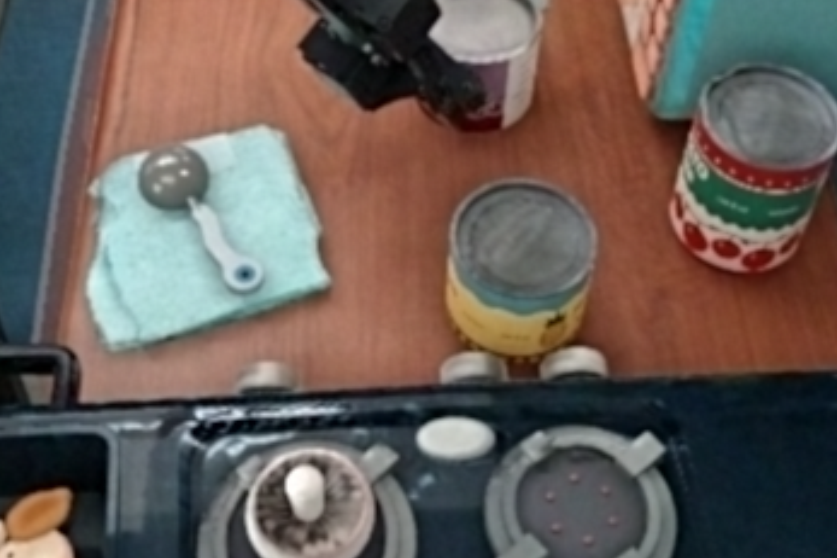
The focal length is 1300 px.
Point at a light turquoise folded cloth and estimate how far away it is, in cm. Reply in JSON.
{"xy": [133, 262], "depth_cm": 61.2}
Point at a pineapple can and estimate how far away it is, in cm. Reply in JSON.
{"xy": [507, 240], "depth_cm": 57.5}
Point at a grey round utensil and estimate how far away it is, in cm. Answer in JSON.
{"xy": [242, 276], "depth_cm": 60.2}
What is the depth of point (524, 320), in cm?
56.3
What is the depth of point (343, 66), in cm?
56.3
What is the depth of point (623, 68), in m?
0.719
